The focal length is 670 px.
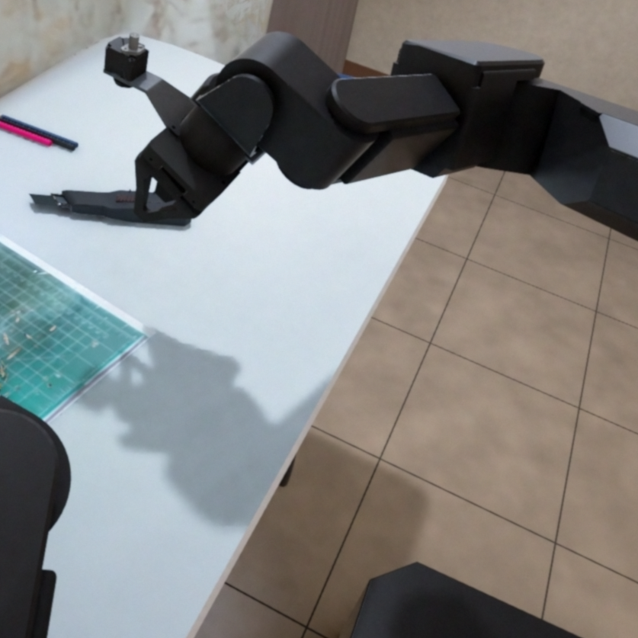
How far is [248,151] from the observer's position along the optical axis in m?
0.486

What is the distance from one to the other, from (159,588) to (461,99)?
45.6 cm

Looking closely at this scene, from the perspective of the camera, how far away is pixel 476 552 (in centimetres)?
138.5

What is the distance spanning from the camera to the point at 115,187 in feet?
2.657

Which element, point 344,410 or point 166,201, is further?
point 344,410

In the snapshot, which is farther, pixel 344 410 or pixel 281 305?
pixel 344 410

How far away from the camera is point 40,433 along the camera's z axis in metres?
0.236

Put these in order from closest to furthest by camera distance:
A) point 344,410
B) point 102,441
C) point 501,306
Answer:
point 102,441 < point 344,410 < point 501,306

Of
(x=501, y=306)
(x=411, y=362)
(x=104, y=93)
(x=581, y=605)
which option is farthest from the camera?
(x=501, y=306)

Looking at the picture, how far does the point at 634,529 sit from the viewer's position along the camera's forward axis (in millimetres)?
1491

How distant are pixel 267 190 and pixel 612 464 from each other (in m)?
1.174

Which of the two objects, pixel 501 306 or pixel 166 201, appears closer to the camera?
pixel 166 201

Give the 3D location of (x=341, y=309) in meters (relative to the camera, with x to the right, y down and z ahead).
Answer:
(0.025, -0.011, 0.735)

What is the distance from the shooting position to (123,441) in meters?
0.576

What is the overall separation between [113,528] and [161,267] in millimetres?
302

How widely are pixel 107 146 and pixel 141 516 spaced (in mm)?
524

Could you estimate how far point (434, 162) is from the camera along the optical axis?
0.593 meters

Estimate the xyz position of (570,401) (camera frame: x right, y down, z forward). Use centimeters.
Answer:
(63.6, 20.7, 171.6)

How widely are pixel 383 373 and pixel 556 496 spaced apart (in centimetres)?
47.3

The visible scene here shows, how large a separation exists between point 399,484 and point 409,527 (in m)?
0.099

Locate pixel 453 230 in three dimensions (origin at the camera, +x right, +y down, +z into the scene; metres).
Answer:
(0.428, -0.281, 2.130)

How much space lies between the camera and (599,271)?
6.940 ft

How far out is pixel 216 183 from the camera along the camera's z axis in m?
0.527
